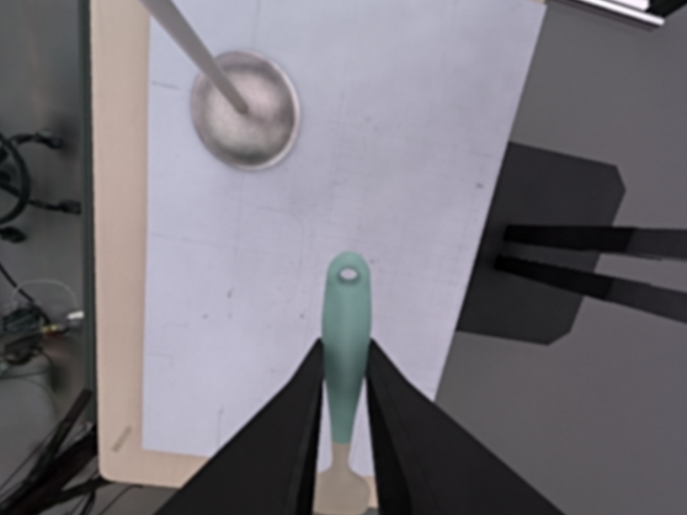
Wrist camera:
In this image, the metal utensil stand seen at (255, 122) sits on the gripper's left.
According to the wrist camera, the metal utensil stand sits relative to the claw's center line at 9.0 centimeters up.
